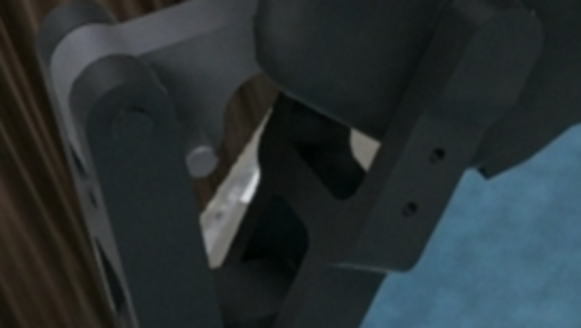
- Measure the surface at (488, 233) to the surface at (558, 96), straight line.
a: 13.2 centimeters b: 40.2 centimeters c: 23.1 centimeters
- b: 40.2 centimeters
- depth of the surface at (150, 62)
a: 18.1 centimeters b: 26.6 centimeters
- a: 18.1 centimeters
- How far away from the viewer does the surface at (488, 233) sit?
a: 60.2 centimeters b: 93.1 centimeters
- a: 60.2 centimeters
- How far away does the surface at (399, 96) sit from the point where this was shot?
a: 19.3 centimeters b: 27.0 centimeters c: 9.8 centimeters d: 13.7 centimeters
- a: 19.3 centimeters
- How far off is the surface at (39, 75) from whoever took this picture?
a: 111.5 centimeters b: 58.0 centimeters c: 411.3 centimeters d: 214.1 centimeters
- a: 111.5 centimeters
